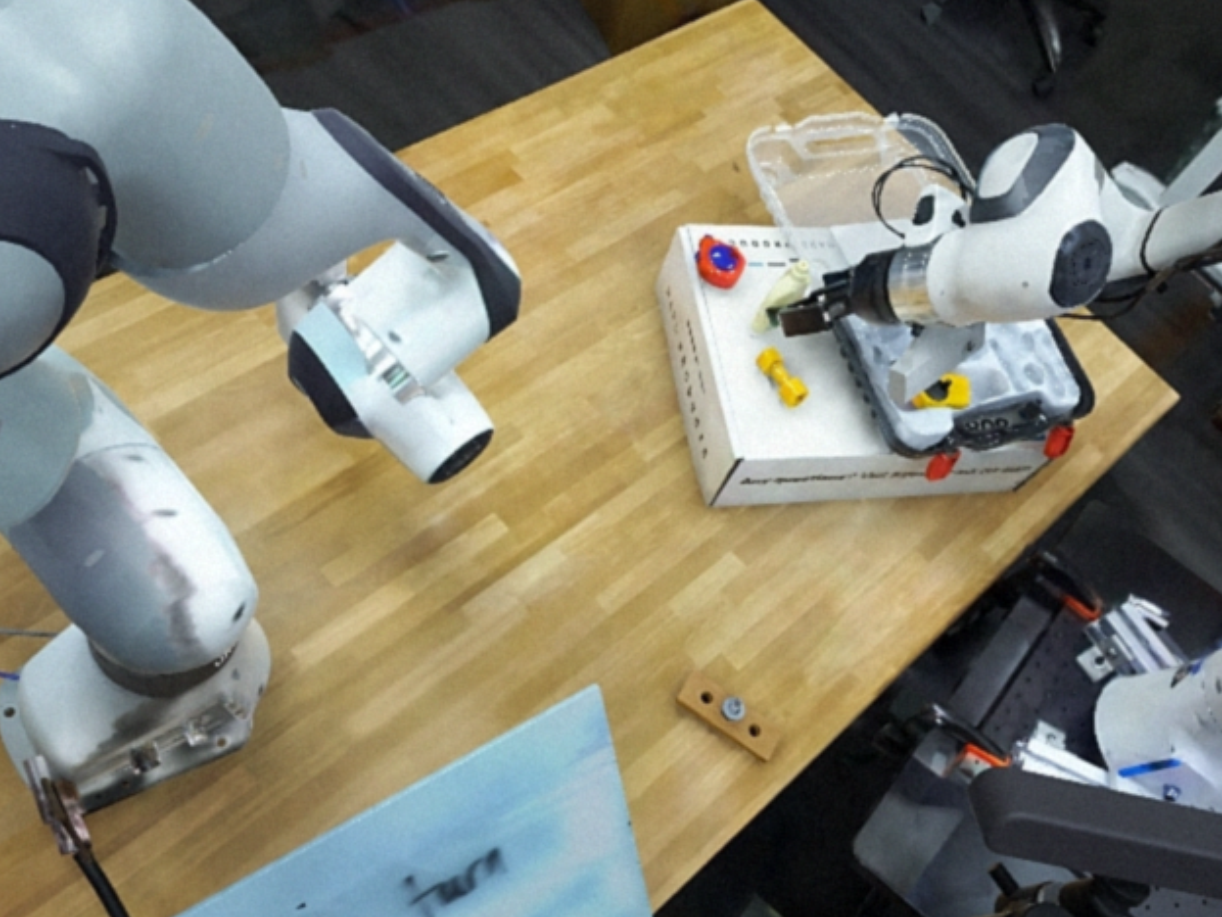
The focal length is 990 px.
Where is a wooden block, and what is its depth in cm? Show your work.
Position in the image: (700, 710)
Endpoints: (683, 684), (775, 747)
Size in the image = √((775 - 683)² + (747 - 684)²) = 112 px
Actual size ≈ 11.5 cm
Depth = focal length × actual size / size in the image = 990 × 11.5 / 112 = 101.7 cm
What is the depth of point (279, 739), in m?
0.931
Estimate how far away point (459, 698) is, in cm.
98.7
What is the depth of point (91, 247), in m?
0.361
